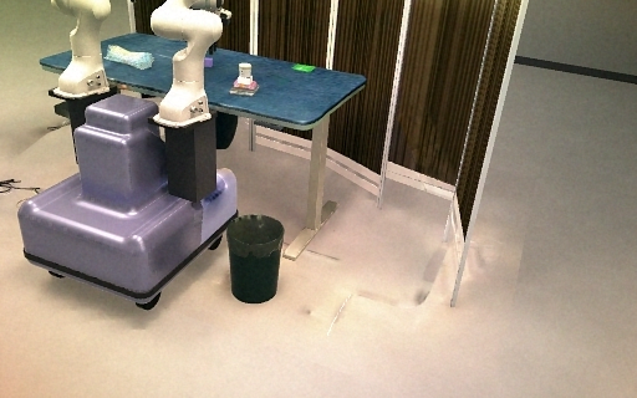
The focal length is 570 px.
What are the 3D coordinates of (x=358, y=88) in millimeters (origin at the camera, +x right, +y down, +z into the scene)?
(193, -525, 2736)

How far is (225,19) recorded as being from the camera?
2.62 m

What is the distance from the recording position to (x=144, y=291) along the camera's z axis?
215.2 cm

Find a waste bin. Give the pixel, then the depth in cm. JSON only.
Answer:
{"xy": [254, 281], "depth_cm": 233.8}

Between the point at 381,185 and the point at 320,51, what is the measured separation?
0.82 metres

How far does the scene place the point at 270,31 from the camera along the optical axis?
329.1cm

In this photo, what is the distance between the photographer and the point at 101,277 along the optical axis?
7.187ft

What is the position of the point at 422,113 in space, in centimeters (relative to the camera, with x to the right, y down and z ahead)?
(50.2, -41.2, 277.8)

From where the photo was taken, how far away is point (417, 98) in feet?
9.08

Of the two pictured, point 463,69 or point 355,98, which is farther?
point 355,98

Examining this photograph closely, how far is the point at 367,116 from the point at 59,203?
1585 mm

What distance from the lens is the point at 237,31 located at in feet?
11.41

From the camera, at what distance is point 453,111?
2.65 meters

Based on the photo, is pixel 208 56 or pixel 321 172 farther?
pixel 208 56

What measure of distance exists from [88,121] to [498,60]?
61.54 inches

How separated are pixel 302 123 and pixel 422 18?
824 mm

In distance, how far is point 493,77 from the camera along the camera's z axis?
2.21m

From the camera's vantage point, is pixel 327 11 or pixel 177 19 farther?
pixel 327 11
